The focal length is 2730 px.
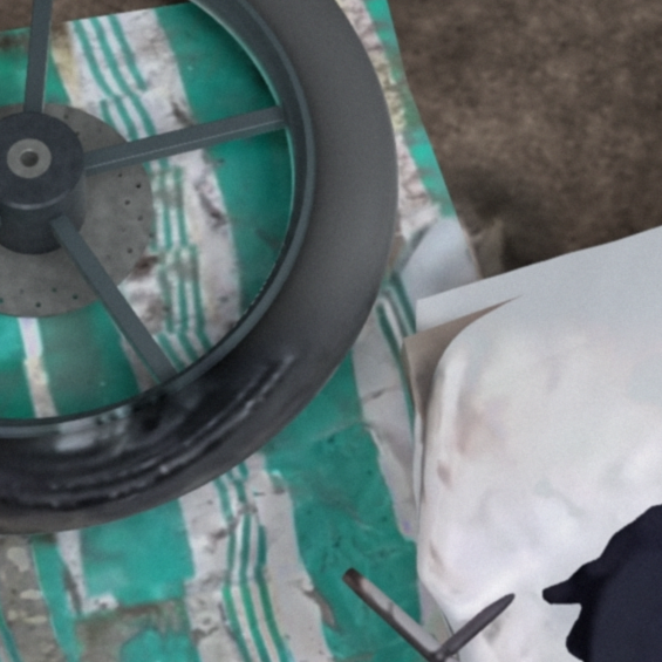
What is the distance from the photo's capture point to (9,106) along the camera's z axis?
6.883 ft

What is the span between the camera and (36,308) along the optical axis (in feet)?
6.664

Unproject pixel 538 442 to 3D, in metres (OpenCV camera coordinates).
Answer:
(0.138, 0.074, 1.812)

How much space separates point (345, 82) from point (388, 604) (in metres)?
0.442

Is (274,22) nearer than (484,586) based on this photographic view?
No

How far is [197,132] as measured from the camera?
80.25 inches

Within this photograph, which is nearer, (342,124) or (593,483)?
(593,483)

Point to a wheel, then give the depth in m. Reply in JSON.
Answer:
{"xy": [28, 198], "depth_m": 1.979}

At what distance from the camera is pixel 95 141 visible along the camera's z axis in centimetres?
209.0

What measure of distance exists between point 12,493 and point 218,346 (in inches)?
7.32

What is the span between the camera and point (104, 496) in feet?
6.242

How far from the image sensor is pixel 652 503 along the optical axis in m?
1.810

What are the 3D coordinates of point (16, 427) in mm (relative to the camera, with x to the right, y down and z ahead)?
(-220, 67, 1917)

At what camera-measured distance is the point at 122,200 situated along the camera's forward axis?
2071mm

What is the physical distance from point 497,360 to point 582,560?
15.3 cm

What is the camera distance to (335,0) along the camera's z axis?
207.3cm

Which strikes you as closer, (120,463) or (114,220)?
(120,463)

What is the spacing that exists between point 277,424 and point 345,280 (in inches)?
4.57
